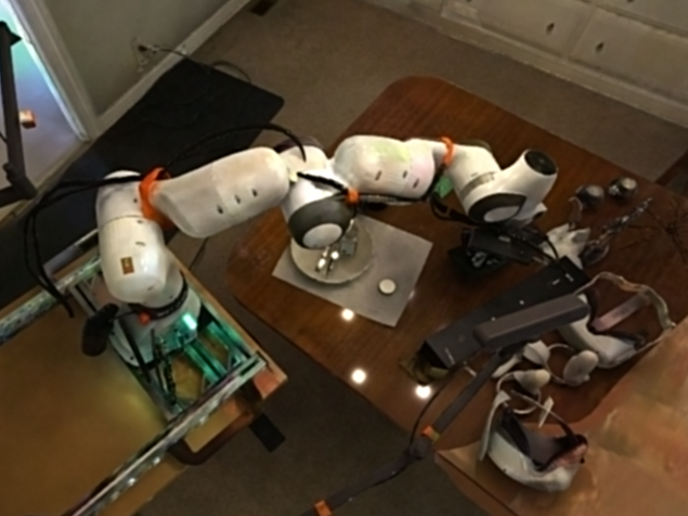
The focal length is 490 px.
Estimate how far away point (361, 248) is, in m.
1.32
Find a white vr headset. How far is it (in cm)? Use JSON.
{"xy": [559, 453], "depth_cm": 98.8}
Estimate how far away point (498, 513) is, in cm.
113.2
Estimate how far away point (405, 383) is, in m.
1.17
